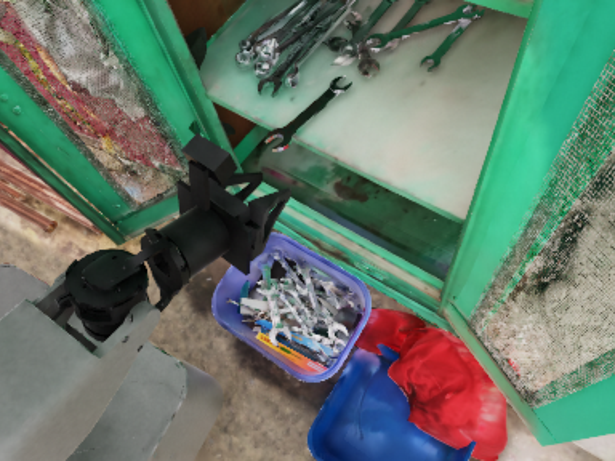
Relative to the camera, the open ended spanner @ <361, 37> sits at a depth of seventy-seven centimetres.
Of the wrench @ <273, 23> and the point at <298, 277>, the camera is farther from the point at <298, 277>.
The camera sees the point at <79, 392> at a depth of thirty-six centimetres.
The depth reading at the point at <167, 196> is ninety-three centimetres.
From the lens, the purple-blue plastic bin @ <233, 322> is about ninety-nine centimetres away.
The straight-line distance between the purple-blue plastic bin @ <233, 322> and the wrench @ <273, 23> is fifty-nine centimetres.
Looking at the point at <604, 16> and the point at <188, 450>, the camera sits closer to the point at <604, 16>.
